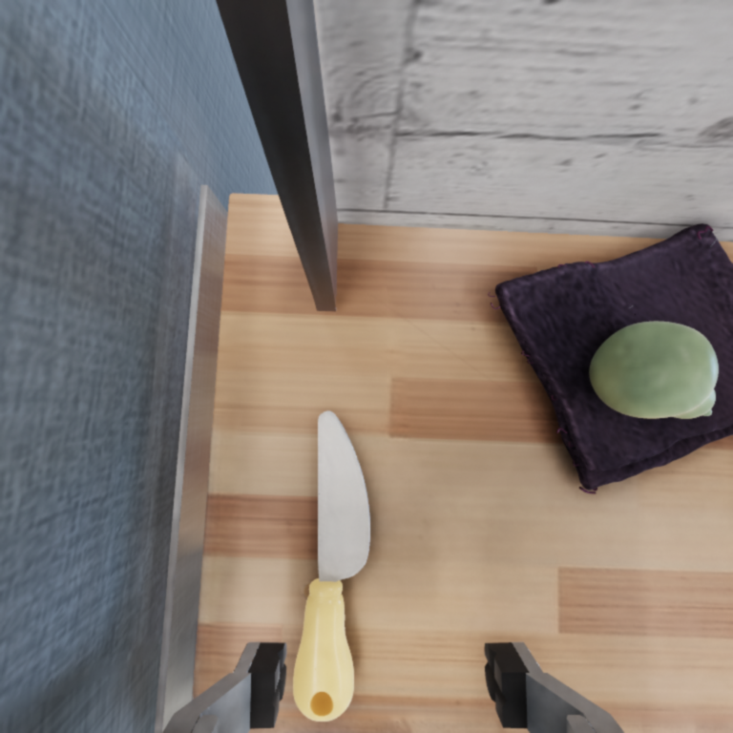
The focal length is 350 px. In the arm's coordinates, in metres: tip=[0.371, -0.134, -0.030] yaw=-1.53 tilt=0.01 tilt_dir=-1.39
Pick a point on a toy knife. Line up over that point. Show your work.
Toy knife: pixel (325, 620)
Where the gripper would land: (381, 611)
Offset right in the image ≈ -0.025 m
Offset up in the image ≈ 0.005 m, ignoring height (the point only appears below the landing spot because of the viewpoint)
Image right, in the arm's axes = (cos(yaw), sin(yaw)) = (cos(-1.53), sin(-1.53)) = (0.041, -0.999)
Image up, in the arm's axes = (-sin(yaw), cos(yaw)) = (0.999, 0.041)
Move = offset right × image right + offset up × image up = -0.025 × (0.041, -0.999) + 0.005 × (0.999, 0.041) = (0.004, 0.025) m
New position = tip + move = (0.371, -0.134) + (0.004, 0.025) = (0.375, -0.109) m
Distance to move = √(0.004² + 0.025²) = 0.025 m
Lined up to begin with (within 0.02 m)? 0.025 ≥ 0.02, so no
